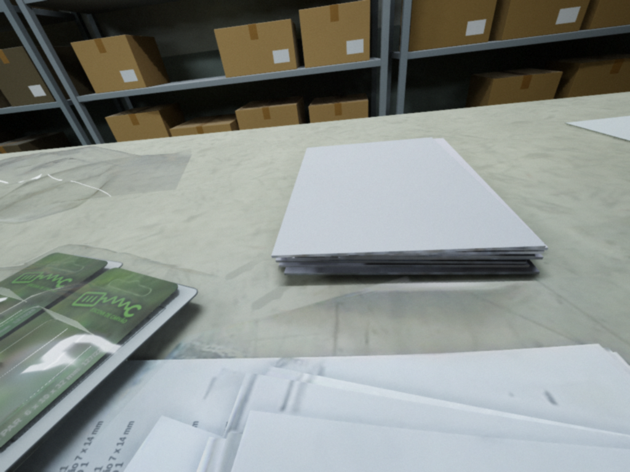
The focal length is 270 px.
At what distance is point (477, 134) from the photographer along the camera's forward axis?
35.0 cm

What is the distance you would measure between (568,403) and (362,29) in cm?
174.3

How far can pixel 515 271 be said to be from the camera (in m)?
0.14

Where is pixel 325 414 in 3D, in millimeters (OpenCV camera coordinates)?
(4, 60, 89)

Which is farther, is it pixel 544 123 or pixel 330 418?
pixel 544 123

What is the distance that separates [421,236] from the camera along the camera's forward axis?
0.488ft

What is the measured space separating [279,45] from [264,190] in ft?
5.15

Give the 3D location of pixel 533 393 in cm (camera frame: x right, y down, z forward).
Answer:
(7.7, 5.6, 9.4)

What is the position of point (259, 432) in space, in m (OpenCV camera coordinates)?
(-0.017, 0.060, 0.082)

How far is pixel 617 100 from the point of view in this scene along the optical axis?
41.4 cm

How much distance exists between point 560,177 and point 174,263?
0.32 meters

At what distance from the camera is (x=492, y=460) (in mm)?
73

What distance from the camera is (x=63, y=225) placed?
0.26 meters

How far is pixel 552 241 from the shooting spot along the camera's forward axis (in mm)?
164

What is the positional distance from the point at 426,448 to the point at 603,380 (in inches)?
2.91

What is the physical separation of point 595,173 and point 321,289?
26.4 cm

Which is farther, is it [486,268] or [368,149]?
[368,149]

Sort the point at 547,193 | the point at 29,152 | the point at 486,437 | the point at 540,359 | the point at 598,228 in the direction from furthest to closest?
the point at 29,152 > the point at 547,193 > the point at 598,228 > the point at 540,359 > the point at 486,437

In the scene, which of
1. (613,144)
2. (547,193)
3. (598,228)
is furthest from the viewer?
(613,144)

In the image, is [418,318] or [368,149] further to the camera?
[368,149]

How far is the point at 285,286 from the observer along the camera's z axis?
0.513ft

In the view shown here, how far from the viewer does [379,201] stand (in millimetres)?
187

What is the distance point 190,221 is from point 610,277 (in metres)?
0.28
